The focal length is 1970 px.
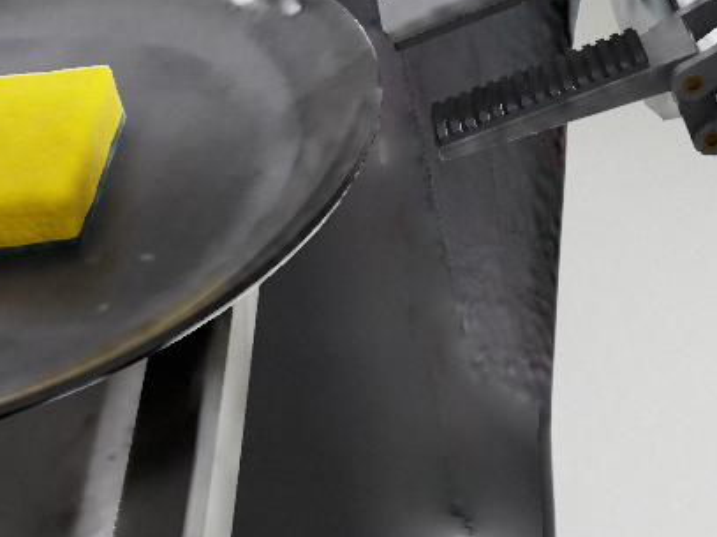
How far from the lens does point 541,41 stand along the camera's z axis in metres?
1.073

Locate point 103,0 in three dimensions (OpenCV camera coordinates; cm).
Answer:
(-8.6, -9.0, 65.5)

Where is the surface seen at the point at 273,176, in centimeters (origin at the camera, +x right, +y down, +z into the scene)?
(-2.4, -2.6, 54.9)

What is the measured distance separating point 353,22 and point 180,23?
0.076 m

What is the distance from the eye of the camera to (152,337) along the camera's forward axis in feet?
1.540

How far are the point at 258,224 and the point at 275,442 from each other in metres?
0.753

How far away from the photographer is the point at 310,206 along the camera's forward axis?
1.674 ft

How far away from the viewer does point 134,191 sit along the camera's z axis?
55.7cm

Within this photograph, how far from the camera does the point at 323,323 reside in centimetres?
120.3

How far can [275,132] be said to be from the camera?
1.869ft

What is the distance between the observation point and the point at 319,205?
50.5 cm

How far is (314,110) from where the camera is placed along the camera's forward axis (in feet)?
1.869

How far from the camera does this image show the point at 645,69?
21.69 inches

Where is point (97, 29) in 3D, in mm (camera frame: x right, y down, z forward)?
(-86, -79, 647)
